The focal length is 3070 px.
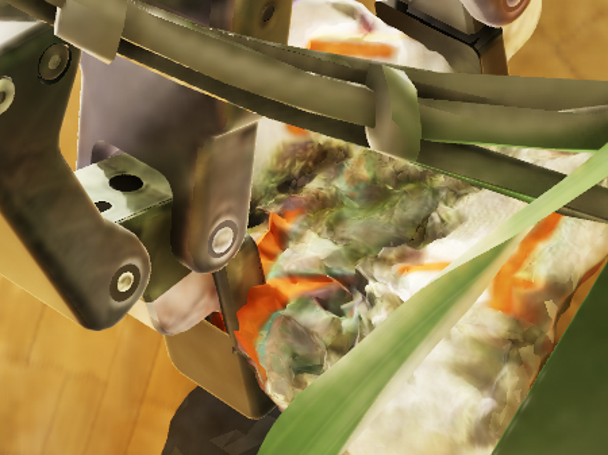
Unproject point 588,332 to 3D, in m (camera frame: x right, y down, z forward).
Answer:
(0.033, 0.012, 0.356)

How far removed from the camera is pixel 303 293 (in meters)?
0.459

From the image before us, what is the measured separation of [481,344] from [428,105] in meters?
0.126

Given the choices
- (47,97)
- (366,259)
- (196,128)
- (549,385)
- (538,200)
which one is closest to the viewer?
(538,200)

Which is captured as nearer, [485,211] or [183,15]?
[183,15]

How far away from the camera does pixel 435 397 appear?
45.2 centimetres

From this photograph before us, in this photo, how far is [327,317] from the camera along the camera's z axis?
17.91 inches

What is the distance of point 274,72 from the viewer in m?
0.333

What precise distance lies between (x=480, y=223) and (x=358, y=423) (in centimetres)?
11.0

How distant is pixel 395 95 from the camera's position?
33.2 cm

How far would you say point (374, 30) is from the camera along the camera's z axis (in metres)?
0.480

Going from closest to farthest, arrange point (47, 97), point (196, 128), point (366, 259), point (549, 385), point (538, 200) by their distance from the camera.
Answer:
point (538, 200), point (549, 385), point (47, 97), point (196, 128), point (366, 259)

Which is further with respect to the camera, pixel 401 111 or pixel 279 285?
pixel 279 285

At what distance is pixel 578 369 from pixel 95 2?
0.233 feet

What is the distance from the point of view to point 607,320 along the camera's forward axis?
0.358 m

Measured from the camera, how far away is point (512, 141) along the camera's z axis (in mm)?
339

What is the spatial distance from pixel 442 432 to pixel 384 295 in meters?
0.023

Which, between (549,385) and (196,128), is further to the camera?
(196,128)

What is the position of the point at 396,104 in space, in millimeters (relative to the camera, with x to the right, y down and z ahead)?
(10, -13, 332)

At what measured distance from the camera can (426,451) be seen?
449 mm

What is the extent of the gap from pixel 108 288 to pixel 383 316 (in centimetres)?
4.6

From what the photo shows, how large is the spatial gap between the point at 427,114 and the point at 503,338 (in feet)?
0.420

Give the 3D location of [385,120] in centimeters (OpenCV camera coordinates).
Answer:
(0.9, -1.2, 33.4)
